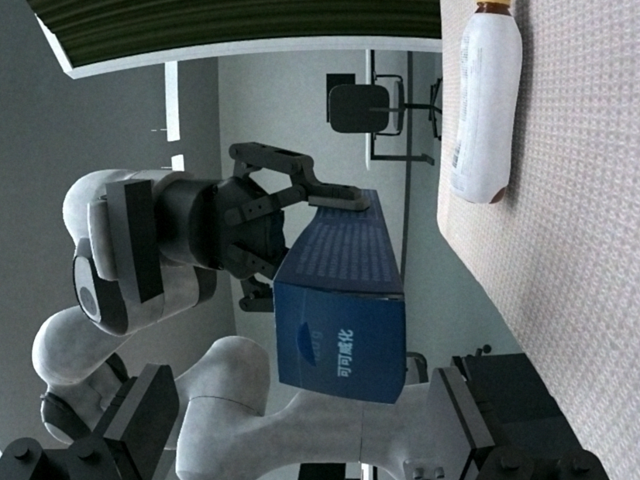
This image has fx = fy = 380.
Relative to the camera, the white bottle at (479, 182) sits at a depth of 345 mm.
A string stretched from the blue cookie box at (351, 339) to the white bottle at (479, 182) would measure 269 mm.
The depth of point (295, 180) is 257 mm.
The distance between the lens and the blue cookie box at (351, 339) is 136 mm.
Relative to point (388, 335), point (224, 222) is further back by 158 mm.
